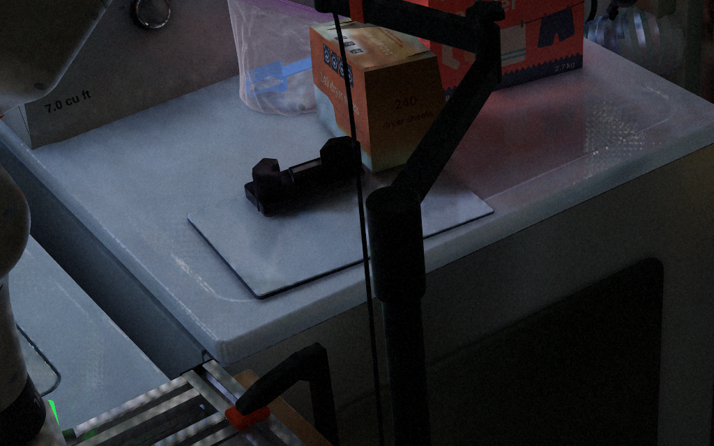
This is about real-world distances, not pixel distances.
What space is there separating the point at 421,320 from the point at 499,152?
0.706m

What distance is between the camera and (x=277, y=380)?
4.639ft

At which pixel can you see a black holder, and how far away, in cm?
[266, 188], 174.5 cm

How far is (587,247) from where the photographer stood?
182.3 centimetres

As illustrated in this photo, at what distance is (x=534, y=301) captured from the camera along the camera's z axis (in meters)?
1.812

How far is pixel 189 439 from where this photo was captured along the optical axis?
1.415m

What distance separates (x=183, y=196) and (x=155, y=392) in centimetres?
39.8

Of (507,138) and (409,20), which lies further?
(507,138)

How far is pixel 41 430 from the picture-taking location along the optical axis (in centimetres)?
124.6

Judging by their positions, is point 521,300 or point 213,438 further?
point 521,300

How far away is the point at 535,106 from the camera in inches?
75.87

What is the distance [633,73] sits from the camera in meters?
1.972

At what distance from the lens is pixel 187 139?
6.322ft

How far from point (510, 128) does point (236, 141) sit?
34.2cm

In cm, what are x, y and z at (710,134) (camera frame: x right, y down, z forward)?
(42.9, -10.8, 185.5)

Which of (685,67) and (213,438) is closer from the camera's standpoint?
(213,438)

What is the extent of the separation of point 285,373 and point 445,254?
335 millimetres

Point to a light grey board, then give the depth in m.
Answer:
(281,250), 1.689 m

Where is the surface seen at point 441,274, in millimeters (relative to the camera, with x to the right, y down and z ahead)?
(94, 58, 1704)
